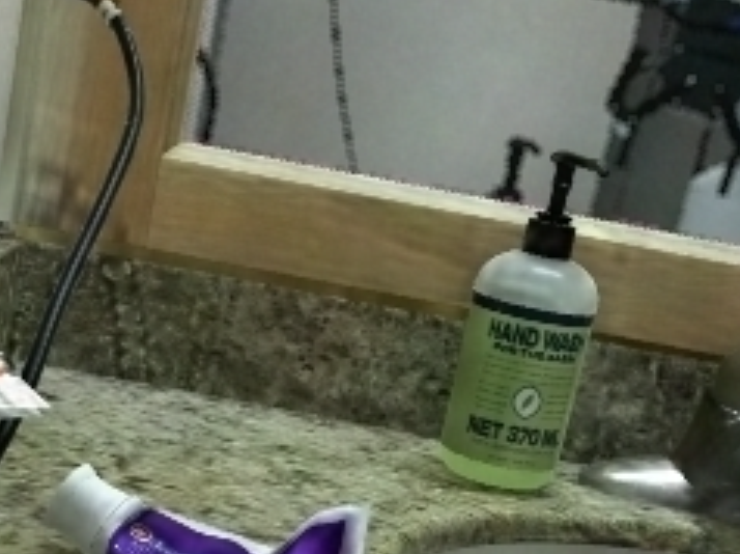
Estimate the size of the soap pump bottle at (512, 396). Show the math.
Physical size ≈ 12.6 cm
Endpoints: (493, 484), (544, 258)
Size in pixels = √((544 − 493)² + (484 − 258)²) = 232 px
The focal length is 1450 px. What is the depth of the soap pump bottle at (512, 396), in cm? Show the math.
Distance from the camera = focal length × physical size / size in pixels = 1450 × 12.6 / 232 = 78.8 cm
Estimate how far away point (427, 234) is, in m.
0.874
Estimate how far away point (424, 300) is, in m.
0.891
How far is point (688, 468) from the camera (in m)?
0.847
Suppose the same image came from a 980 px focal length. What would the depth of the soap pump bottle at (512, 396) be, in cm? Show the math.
Distance from the camera = focal length × physical size / size in pixels = 980 × 12.6 / 232 = 53.2 cm
